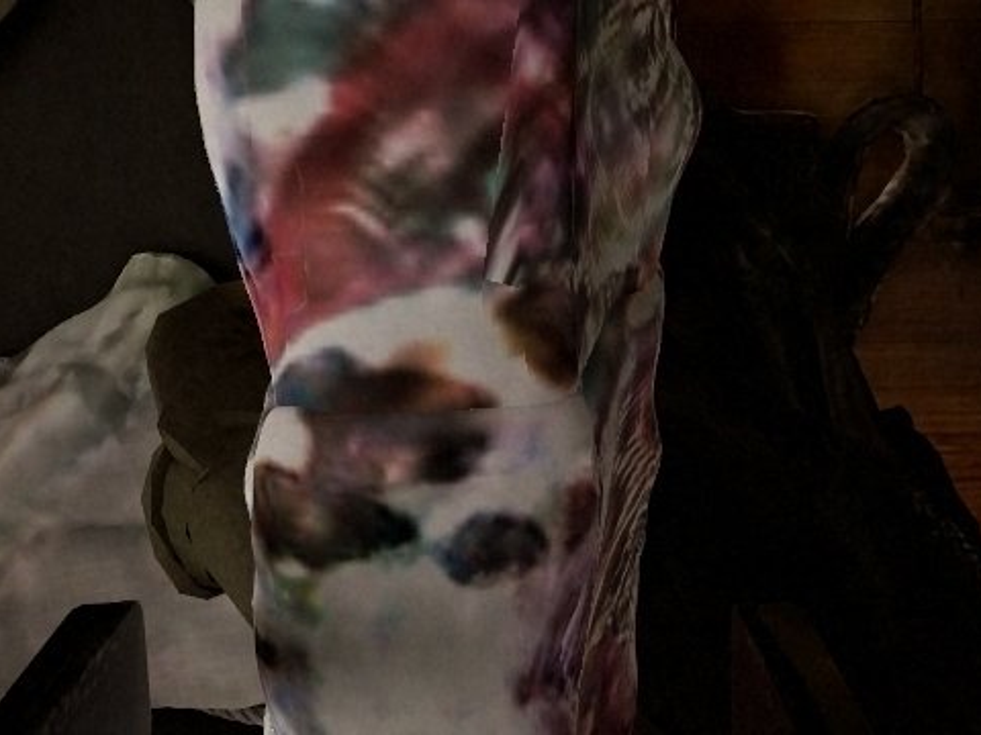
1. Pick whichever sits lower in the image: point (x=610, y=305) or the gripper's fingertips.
the gripper's fingertips
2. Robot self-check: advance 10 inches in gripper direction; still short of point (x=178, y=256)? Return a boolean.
true
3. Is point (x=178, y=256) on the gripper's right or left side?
left
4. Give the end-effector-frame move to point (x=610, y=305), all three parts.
right 0.8 inches; up 1.6 inches; forward 0.6 inches
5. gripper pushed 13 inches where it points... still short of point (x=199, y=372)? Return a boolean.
false
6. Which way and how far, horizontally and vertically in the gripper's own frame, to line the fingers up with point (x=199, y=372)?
left 4.0 inches; down 0.7 inches
